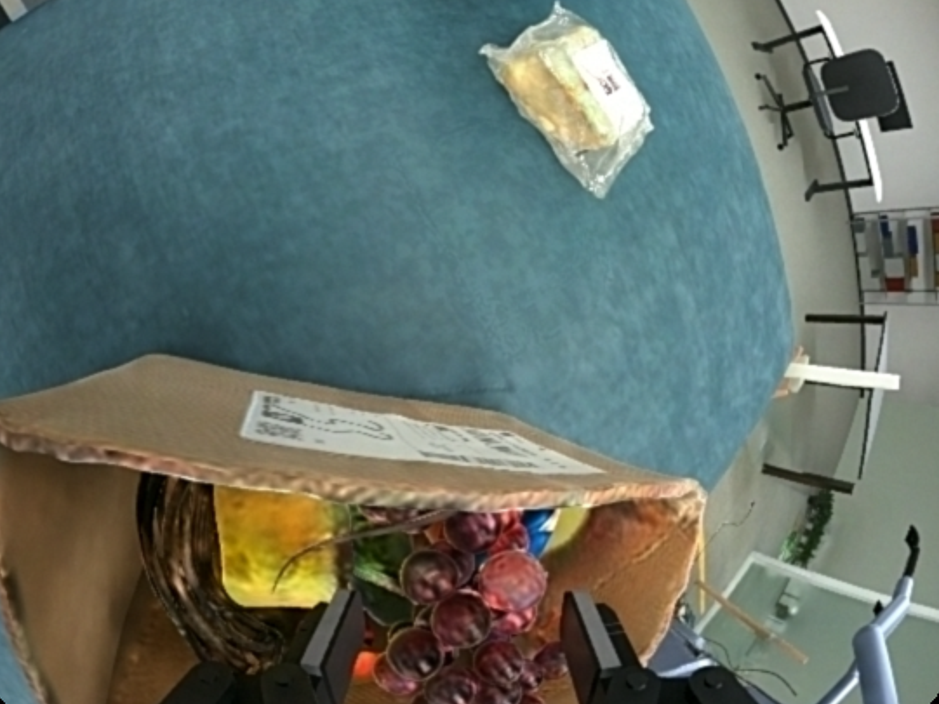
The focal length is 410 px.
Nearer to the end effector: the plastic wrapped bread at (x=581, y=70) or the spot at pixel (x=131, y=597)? the spot at pixel (x=131, y=597)
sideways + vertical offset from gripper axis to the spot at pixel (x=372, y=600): left: 4.3 centimeters, down: 4.0 centimeters
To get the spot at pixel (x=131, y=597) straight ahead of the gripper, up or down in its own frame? down
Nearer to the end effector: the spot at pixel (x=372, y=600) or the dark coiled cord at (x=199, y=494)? the spot at pixel (x=372, y=600)
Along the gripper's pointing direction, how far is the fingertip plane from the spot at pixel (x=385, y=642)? 6.0 centimeters
